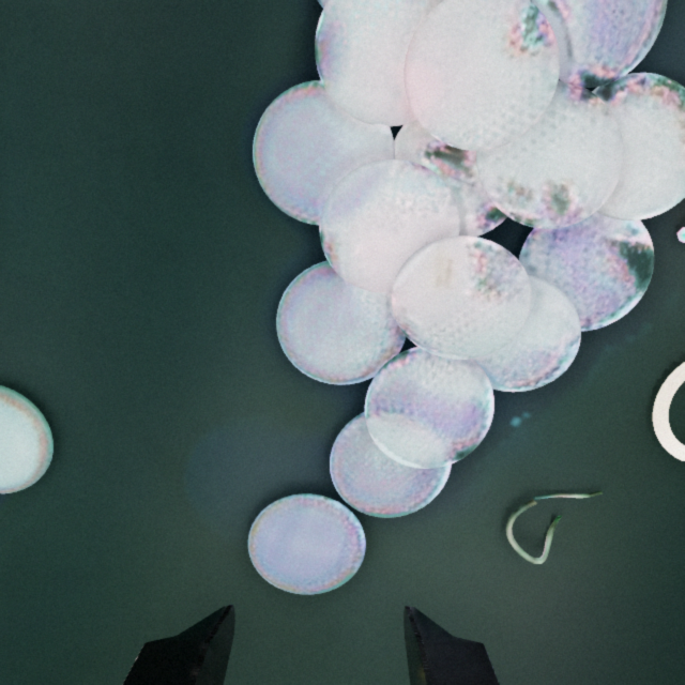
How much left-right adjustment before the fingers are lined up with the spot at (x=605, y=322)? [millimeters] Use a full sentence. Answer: In the left-right direction, the spot at (x=605, y=322) is displaced from the claw by 69 millimeters right.
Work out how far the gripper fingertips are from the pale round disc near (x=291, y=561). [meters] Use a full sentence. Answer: Distance from the claw tips to the pale round disc near (x=291, y=561) is estimated at 0.023 meters.
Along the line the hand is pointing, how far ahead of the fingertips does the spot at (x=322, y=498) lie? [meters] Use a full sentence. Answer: Along the tool axis, the spot at (x=322, y=498) sits beyond the tool tip by 0.019 meters.
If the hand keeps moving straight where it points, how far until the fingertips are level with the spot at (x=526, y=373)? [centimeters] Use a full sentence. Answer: The approach-axis offset between the TCP and the spot at (x=526, y=373) is 0.6 centimeters.
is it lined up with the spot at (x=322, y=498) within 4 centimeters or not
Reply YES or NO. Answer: YES
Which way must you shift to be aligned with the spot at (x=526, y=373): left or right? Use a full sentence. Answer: With respect to the fingers, the spot at (x=526, y=373) is located on the right.
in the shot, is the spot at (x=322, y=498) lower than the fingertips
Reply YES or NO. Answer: NO.
